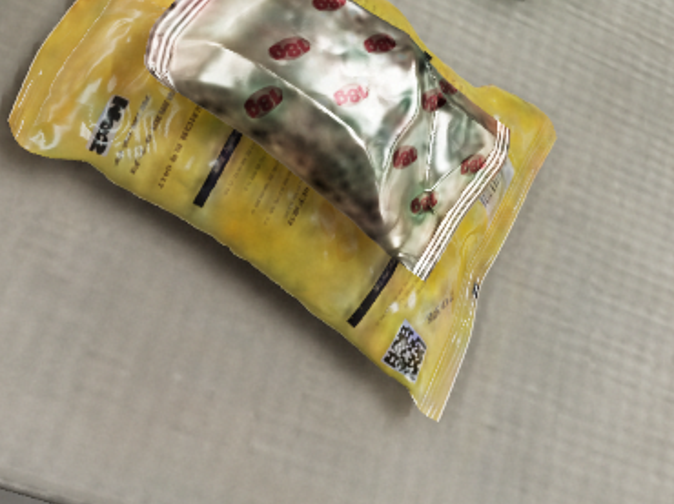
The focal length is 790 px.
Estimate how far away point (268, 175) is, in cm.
34.4
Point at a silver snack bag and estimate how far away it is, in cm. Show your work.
Location: (377, 133)
Edge pixels: (281, 163), (388, 21)
Span in the image = √((388 − 281)² + (163 − 21)²) = 178 px
Actual span ≈ 7.7 cm
Depth = focal length × actual span ÷ span in the image = 790 × 7.7 ÷ 178 = 34.2 cm
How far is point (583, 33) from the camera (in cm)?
48.2
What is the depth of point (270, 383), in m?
0.37
